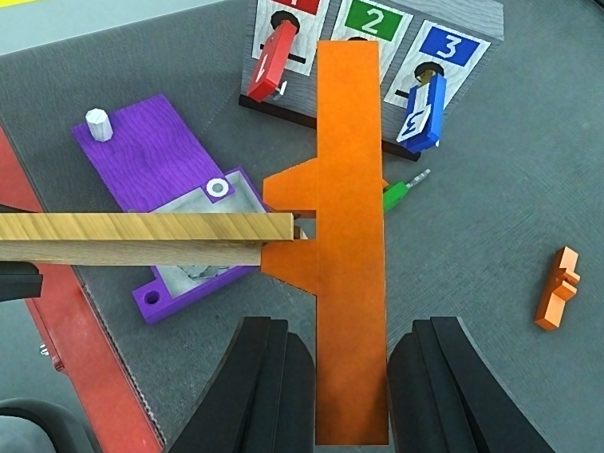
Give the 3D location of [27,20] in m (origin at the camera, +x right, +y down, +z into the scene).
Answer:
(-0.923, -0.703, 1.447)

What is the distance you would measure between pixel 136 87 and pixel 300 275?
436 millimetres

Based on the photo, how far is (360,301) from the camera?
0.099 metres

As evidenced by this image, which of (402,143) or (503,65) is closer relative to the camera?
(402,143)

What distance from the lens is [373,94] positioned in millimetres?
104

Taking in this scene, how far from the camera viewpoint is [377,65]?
105mm

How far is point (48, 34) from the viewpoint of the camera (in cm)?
143.8

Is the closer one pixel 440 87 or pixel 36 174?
pixel 440 87

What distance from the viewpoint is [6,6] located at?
1.455 m

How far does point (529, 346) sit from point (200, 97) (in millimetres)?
430

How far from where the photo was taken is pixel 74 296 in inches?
14.55

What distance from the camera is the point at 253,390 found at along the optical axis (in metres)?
0.083

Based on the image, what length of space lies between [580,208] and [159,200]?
19.11 inches

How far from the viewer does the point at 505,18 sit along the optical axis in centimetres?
65.1

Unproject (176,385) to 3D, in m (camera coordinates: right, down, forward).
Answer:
(-0.097, 0.123, 0.354)

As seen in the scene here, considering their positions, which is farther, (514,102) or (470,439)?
(514,102)

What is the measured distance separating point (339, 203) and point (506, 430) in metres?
0.055
